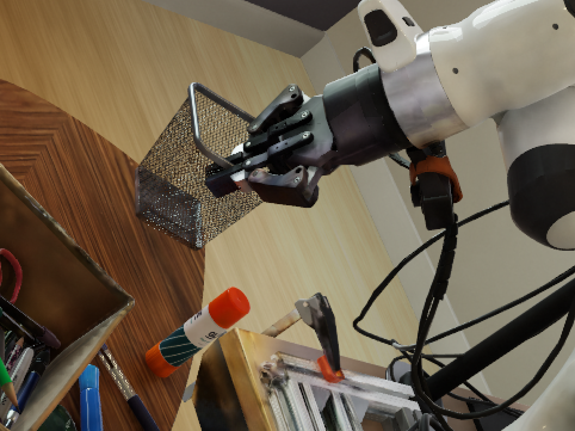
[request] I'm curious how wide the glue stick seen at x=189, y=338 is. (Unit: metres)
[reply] Approximately 0.03 m
